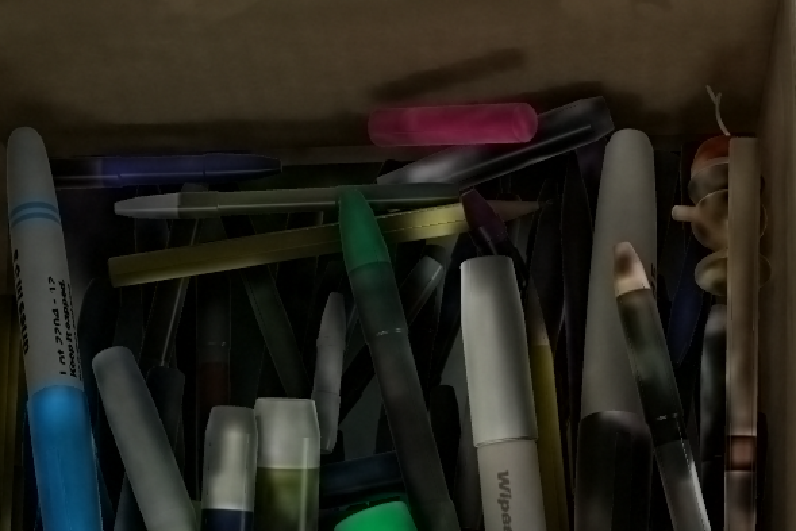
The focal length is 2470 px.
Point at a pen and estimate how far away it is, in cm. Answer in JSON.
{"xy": [393, 197], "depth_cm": 60.5}
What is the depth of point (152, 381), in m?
0.59
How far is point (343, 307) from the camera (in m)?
0.60
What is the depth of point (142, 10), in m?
0.58
